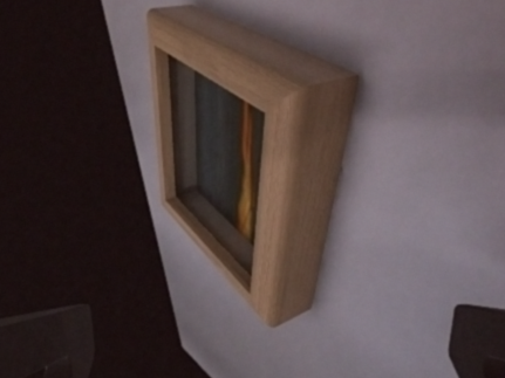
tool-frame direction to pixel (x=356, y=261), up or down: down
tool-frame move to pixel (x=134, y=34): 0.080 m left; 0.097 m up; 0.236 m forward
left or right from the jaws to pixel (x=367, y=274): right
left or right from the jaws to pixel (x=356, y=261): right
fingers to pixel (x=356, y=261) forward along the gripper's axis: 0.074 m
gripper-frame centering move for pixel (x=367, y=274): 0.045 m right; 0.015 m down
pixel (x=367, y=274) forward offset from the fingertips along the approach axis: 0.070 m
